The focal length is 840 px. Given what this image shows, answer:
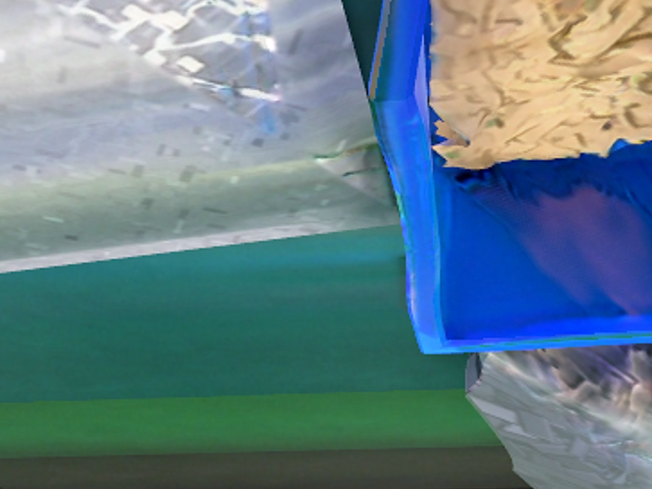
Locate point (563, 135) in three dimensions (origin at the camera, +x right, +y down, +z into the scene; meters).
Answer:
(0.075, -0.035, 0.269)

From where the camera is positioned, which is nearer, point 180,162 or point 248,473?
point 180,162

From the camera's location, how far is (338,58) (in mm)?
246

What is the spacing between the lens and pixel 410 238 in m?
0.206

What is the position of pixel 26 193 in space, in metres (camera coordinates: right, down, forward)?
(-0.106, -0.018, 0.296)

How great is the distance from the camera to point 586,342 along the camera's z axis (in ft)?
0.836

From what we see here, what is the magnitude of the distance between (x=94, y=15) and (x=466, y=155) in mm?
125

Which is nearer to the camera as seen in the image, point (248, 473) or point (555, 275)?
point (555, 275)

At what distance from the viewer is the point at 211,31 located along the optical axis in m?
0.230

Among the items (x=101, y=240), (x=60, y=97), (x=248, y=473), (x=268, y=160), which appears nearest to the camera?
(x=60, y=97)

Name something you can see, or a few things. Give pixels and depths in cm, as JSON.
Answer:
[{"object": "tan crumpled material", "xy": [541, 42], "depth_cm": 22.6}]

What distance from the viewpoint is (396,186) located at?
189 millimetres

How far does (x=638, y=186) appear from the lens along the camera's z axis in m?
0.275

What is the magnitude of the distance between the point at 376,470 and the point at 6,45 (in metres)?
0.535

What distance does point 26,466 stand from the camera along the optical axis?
0.682 meters

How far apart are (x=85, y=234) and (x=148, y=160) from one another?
5.7cm

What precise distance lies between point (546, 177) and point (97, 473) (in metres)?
0.540

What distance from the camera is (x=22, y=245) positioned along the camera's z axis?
0.327m
